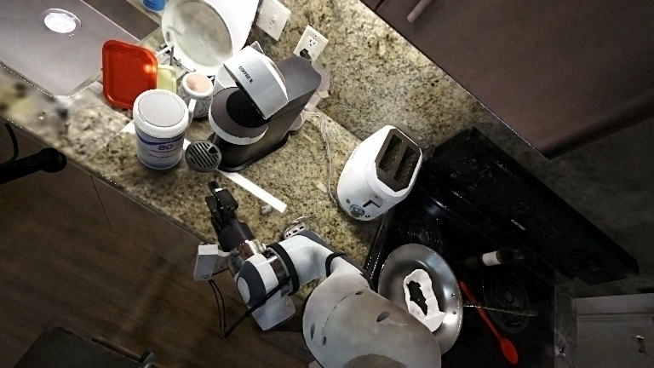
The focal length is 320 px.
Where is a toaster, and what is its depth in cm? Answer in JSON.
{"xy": [379, 180], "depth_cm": 92.6}
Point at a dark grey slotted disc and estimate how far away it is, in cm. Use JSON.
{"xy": [203, 158], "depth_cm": 84.9}
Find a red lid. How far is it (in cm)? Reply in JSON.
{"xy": [120, 82], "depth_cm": 82.9}
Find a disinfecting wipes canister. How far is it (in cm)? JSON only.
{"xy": [160, 150], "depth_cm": 75.6}
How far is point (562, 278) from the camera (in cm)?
125.6
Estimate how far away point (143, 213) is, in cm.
98.9
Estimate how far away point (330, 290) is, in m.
0.417
